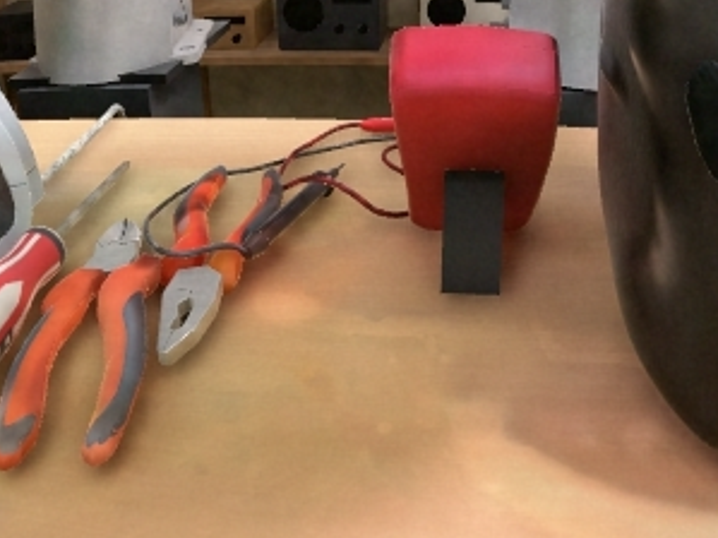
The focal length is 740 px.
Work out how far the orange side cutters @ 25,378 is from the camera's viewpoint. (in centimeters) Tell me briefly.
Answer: 27.1 centimeters from the camera.
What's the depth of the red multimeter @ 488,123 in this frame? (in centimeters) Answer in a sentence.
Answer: I'd say 29.3 centimeters.
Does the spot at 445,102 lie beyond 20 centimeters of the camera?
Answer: Yep.
